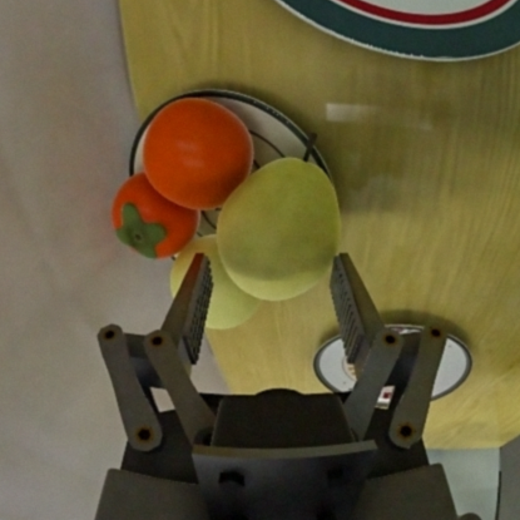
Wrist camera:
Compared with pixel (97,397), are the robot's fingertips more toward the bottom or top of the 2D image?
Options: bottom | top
top
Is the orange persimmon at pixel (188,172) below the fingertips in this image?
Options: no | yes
no
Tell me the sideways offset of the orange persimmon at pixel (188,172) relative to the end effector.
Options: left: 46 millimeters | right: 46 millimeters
left: 46 millimeters
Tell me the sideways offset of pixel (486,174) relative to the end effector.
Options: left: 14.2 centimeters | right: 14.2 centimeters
right: 14.2 centimeters
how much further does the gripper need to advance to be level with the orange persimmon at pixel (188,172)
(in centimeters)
2.1 centimeters
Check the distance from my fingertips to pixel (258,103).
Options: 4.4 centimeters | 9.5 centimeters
9.5 centimeters
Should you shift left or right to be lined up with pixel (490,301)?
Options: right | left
right
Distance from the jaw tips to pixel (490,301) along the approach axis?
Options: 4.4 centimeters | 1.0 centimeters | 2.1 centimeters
1.0 centimeters
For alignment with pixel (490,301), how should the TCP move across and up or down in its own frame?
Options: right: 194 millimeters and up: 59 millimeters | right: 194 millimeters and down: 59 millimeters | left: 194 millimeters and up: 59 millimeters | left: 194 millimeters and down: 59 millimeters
right: 194 millimeters and down: 59 millimeters
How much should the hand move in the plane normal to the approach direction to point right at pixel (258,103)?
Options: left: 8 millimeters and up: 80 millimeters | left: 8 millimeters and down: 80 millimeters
left: 8 millimeters and up: 80 millimeters
